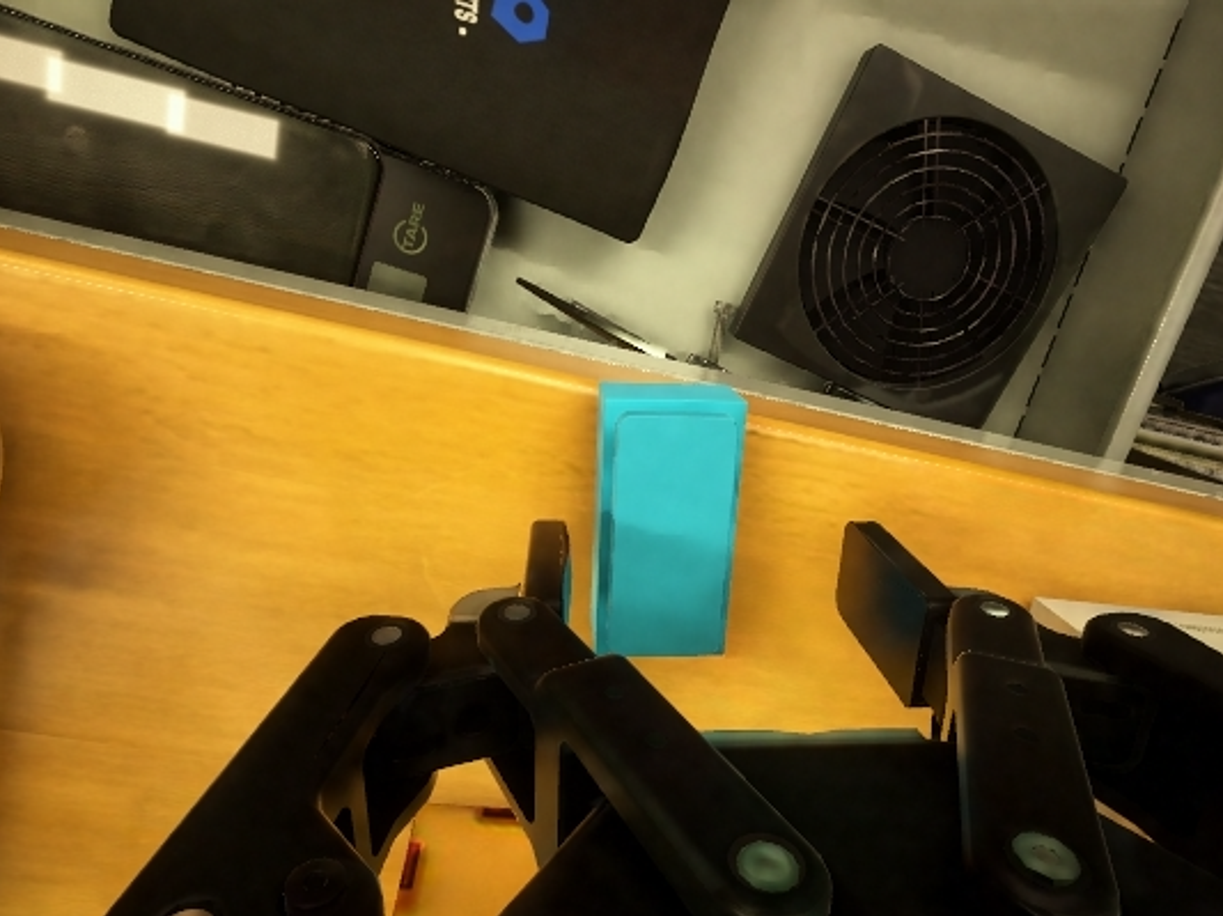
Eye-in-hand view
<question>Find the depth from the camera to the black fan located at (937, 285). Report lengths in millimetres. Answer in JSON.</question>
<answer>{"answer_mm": 325}</answer>
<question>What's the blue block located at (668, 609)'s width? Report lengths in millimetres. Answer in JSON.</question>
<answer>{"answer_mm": 33}</answer>
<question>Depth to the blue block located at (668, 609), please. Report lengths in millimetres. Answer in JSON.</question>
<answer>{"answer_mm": 175}</answer>
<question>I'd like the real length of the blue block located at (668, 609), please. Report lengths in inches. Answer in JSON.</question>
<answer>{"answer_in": 2.5}</answer>
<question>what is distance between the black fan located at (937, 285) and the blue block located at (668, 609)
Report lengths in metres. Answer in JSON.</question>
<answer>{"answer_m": 0.227}</answer>
